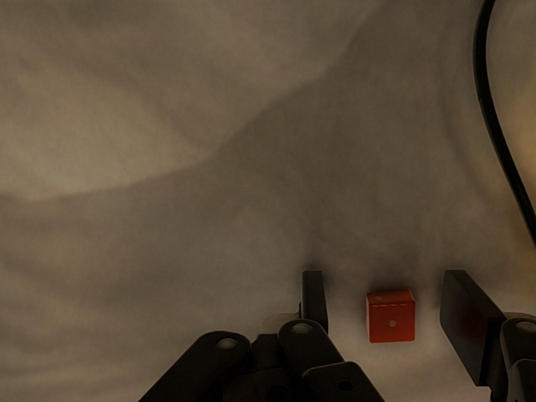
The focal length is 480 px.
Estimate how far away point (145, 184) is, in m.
0.160
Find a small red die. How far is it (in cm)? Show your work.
Pixel: (394, 323)
Opposite edges: (389, 291), (392, 342)
Apparent size = √((392 − 389)² + (342 − 291)²) = 51 px
Actual size ≈ 1.8 cm
Depth = focal length × actual size / apparent size = 480 × 1.8 / 51 = 16.9 cm
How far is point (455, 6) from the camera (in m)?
0.155
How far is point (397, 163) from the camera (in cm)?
16.7
